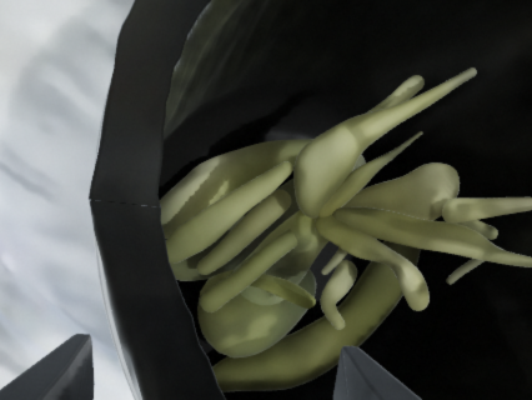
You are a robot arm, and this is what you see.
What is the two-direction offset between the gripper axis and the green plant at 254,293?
0.8 inches to the right, 4.9 inches down.

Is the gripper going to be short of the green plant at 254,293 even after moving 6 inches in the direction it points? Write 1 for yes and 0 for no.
1

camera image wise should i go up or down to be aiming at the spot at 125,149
Up.

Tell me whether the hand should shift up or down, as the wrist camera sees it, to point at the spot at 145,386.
Down.

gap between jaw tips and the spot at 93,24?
13.7 inches.

